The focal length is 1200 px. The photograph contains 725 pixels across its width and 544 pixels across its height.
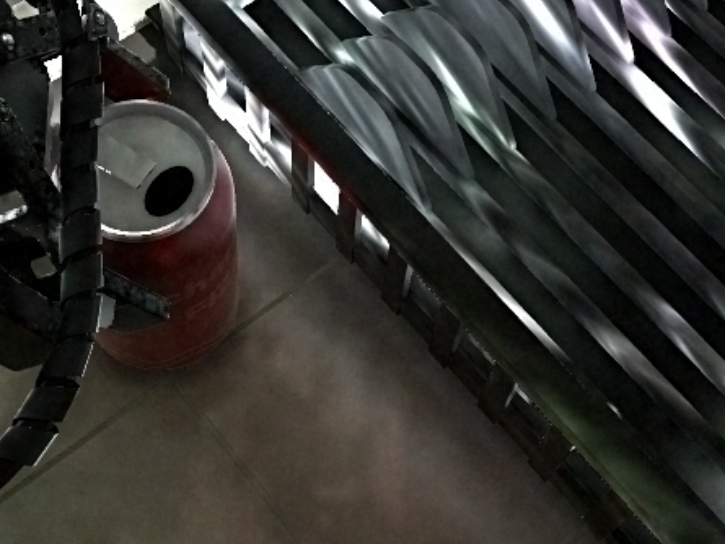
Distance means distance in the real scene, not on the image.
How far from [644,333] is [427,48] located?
6.35 inches

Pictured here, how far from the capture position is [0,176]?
0.355 metres

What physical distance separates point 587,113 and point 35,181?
0.297 meters

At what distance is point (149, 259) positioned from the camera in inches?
16.07

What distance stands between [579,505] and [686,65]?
0.741 ft

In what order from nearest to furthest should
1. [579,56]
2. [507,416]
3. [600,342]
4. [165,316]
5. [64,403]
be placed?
[64,403] < [165,316] < [507,416] < [600,342] < [579,56]

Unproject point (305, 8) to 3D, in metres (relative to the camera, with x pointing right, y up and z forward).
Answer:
(-0.027, 0.126, 0.573)

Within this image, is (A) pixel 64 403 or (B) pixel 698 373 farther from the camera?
(B) pixel 698 373

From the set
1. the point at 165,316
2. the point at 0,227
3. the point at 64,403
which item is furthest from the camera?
the point at 165,316

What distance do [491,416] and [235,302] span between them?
115 mm

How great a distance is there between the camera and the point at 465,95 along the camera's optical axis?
55.1 cm

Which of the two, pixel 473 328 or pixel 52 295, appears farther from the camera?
pixel 473 328

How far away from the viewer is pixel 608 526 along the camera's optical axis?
0.460 meters

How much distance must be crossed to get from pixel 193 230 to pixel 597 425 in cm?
15.1

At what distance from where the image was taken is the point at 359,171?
43.8 cm

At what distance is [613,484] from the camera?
401mm

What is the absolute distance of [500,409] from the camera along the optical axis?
1.569ft

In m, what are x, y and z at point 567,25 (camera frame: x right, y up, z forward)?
(0.093, 0.112, 0.547)

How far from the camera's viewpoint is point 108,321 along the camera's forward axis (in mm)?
387

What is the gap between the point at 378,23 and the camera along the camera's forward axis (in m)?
0.573

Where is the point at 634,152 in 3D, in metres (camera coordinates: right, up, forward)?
(0.125, 0.055, 0.557)

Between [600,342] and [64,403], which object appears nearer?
[64,403]

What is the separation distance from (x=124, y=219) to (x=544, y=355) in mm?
150
